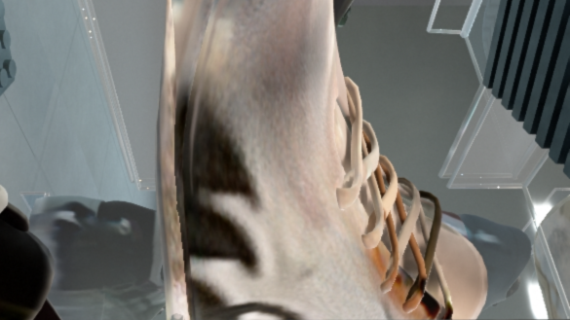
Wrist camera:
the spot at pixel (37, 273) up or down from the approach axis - Down.
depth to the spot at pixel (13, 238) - 7.1 in.
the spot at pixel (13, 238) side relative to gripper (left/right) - Left.
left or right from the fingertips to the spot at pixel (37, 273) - Left.
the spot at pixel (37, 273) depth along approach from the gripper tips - 1.2 in.
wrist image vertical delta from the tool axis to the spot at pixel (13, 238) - 3.4 in down.
